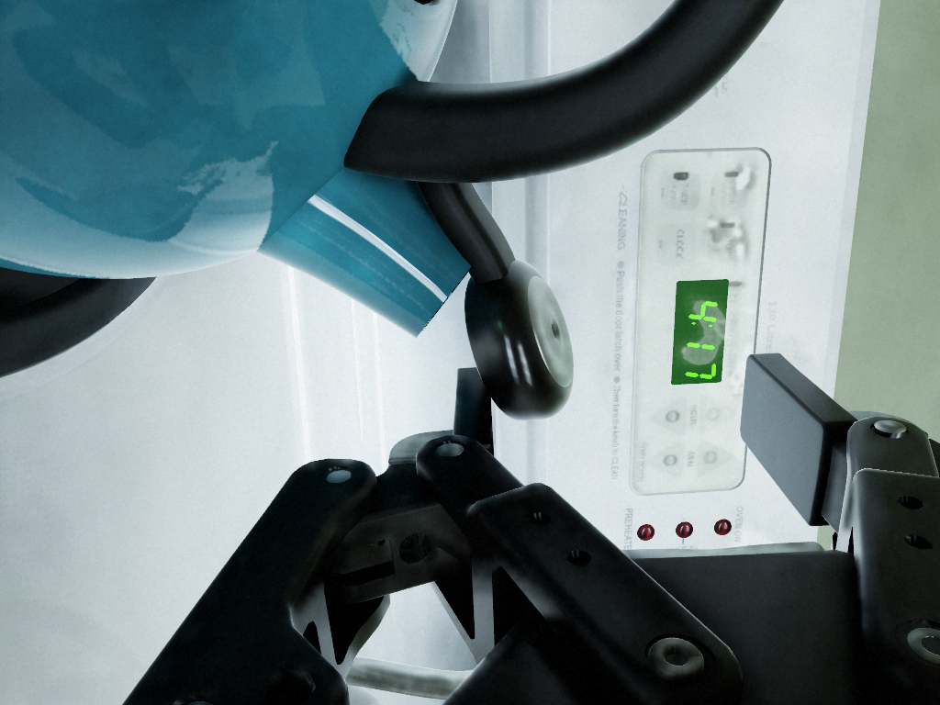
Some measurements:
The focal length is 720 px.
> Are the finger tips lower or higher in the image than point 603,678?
The finger tips are higher in the image.
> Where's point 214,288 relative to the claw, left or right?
I'm going with left.
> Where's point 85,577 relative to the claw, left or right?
I'm going with left.
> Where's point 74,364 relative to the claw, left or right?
I'm going with left.
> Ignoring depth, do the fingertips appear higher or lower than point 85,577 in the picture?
The fingertips are higher in the picture.
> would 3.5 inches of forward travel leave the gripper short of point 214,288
yes
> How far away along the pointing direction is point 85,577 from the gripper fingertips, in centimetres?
About 2.7 centimetres along the axis.
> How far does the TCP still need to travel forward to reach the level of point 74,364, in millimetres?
43 millimetres from the fingertips.
